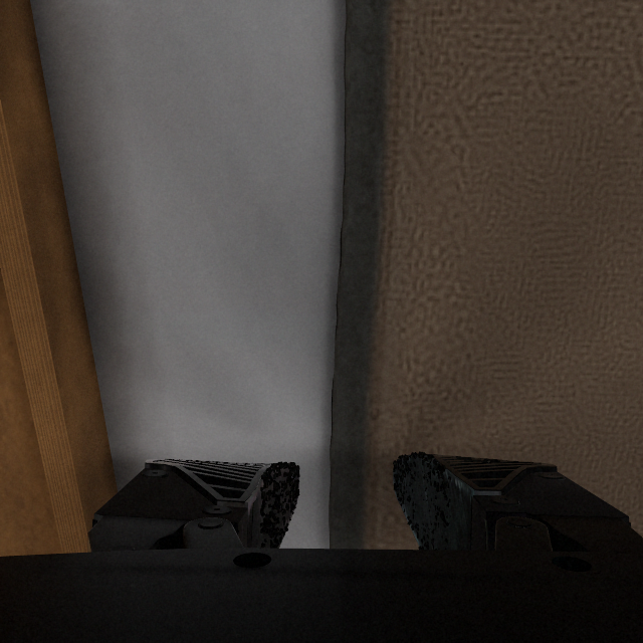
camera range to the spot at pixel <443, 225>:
6 inches
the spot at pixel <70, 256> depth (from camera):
7 inches
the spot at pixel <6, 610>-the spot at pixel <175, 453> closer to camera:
the spot at pixel <6, 610>
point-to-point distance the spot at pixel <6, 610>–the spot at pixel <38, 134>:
5 inches
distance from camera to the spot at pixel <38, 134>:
6 inches
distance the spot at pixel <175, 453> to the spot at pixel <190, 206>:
3 inches
